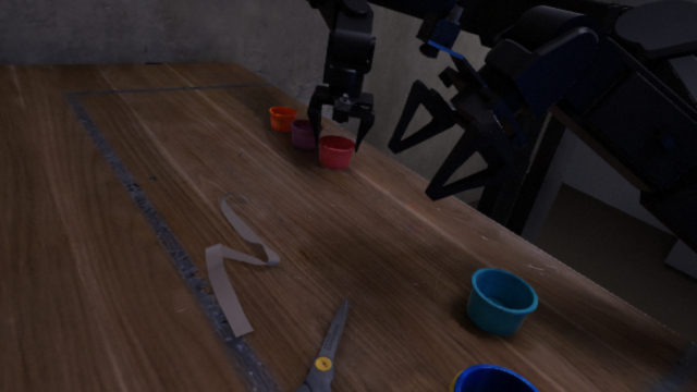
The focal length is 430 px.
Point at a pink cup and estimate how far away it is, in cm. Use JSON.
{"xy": [330, 154], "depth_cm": 76.2}
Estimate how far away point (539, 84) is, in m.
0.382
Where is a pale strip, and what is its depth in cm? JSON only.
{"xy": [228, 297], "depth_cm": 46.0}
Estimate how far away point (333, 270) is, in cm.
53.1
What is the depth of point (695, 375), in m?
0.473
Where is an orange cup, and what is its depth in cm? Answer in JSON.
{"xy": [280, 121], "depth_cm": 88.1}
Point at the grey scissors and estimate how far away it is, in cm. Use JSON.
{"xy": [318, 381], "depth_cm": 37.6}
